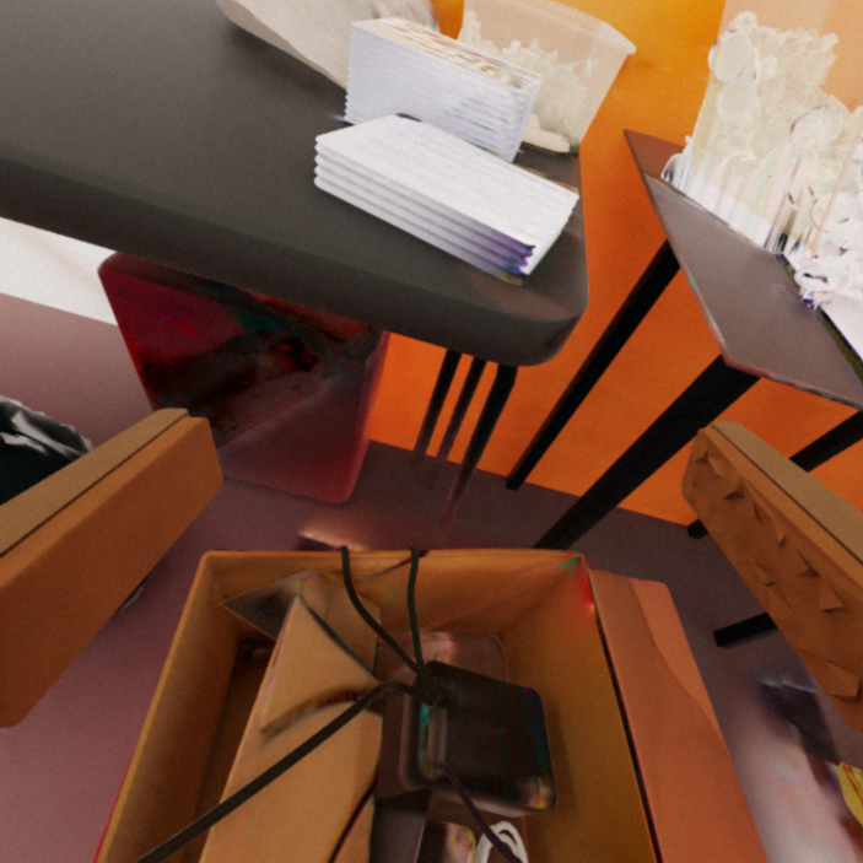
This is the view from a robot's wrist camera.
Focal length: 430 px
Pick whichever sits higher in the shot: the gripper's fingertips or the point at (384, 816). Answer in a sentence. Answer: In the shot, the gripper's fingertips appear higher than the point at (384, 816).
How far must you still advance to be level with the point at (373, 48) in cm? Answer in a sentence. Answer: The along-axis distance from the fingertips to the point at (373, 48) works out to 30.4 centimetres.
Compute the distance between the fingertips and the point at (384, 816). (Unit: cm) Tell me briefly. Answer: Distance from the fingertips to the point at (384, 816): 32.0 centimetres.
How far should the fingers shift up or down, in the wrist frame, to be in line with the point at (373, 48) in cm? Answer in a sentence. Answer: To bring the jaws onto the point at (373, 48) vertically in the wrist view, the gripper should travel 12.9 centimetres up.
